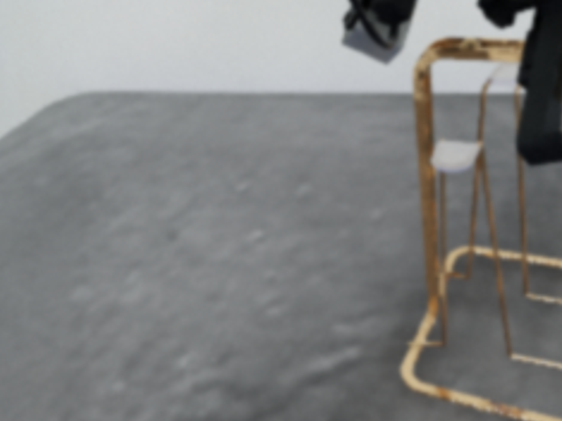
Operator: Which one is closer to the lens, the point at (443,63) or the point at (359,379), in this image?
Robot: the point at (359,379)
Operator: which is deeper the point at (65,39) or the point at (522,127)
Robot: the point at (65,39)
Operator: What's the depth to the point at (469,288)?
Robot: around 46.3 cm
